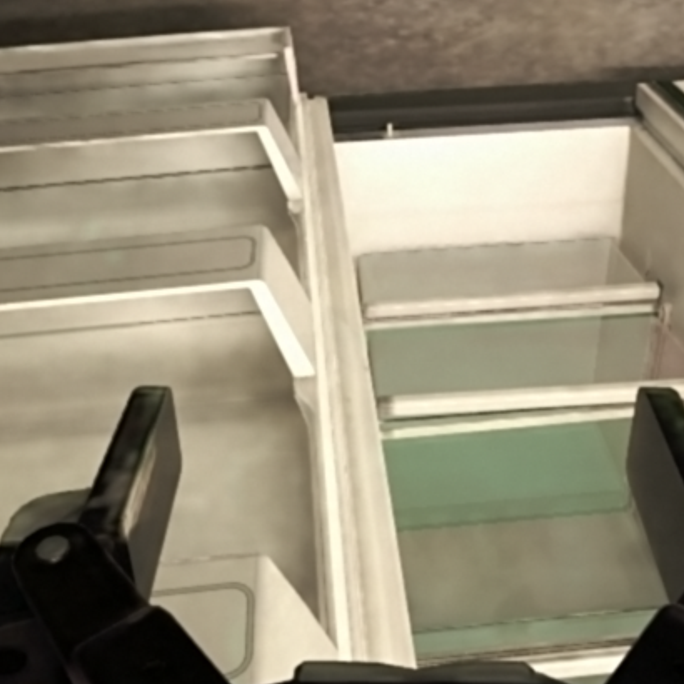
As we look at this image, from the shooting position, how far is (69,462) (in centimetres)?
76.5

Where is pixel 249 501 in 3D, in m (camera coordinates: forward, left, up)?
(0.714, 0.069, -0.119)

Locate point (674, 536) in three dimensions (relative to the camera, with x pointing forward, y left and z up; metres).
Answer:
(0.148, -0.054, -0.031)

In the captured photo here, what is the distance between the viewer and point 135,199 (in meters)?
1.05

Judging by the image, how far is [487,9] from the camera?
148.2 cm

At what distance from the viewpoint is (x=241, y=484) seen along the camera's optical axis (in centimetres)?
72.9

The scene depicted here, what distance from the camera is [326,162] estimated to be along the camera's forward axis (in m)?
1.21

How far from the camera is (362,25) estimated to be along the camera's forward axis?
1.49 m

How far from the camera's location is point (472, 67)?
60.47 inches

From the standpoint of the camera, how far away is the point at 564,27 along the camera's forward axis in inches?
59.31

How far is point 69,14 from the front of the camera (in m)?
1.45
